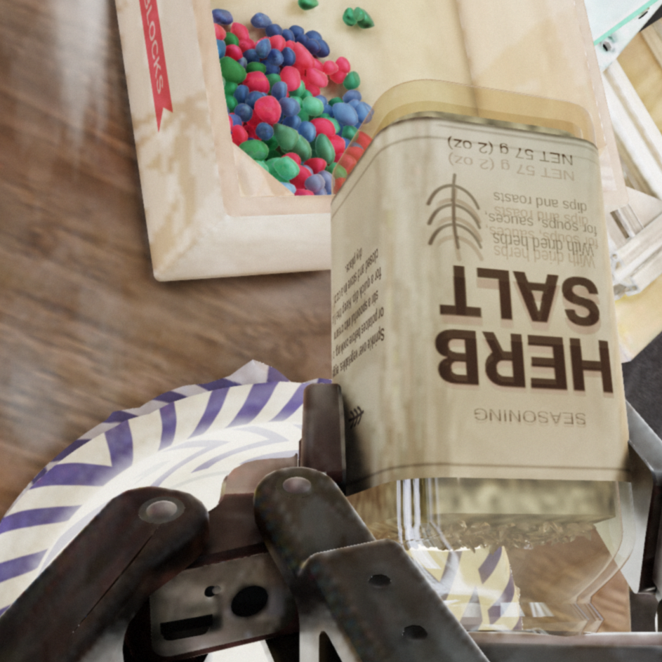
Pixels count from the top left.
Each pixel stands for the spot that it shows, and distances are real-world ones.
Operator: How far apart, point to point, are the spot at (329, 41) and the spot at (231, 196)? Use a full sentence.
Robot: The estimated distance from the spot at (231, 196) to the spot at (329, 41) is 11.4cm.
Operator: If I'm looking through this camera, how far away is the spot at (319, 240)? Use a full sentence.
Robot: The spot at (319, 240) sits 23.9cm from the camera.
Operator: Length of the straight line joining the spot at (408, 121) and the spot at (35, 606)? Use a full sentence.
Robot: A straight line from the spot at (408, 121) to the spot at (35, 606) would be 9.5cm long.
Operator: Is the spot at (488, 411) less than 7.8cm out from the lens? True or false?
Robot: False.
